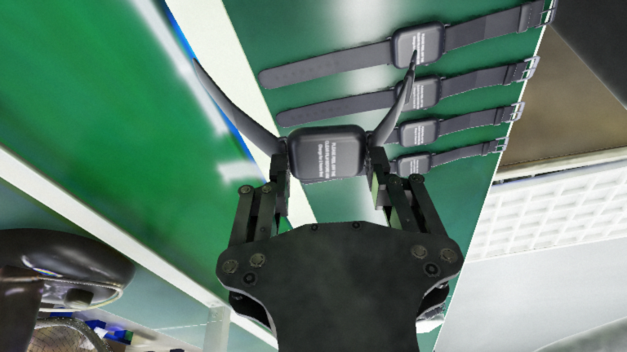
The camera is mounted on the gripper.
Estimate the true distance between the black smartwatch at (313, 157) and the black desk fan at (74, 274). Use millimeters.
533

Who's closer to the camera, the black smartwatch at (313, 157) or the black desk fan at (74, 274)?
black smartwatch

Looking at this photo, what's the depth of the spot at pixel (282, 87) in millimeters?
313

Ranking the spot at pixel (546, 348) and the spot at pixel (29, 236) by distance from the camera, which comes out farther?
spot at pixel (29, 236)

Which one is more in the foreground, the spot at pixel (197, 96) or the spot at pixel (273, 187)?
spot at pixel (273, 187)

Which of the spot at pixel (169, 243) and the spot at pixel (597, 5) is at the greater distance from the camera?
spot at pixel (169, 243)

How far does the spot at pixel (29, 236) sit from the spot at pixel (169, 243) in millimeters?
191

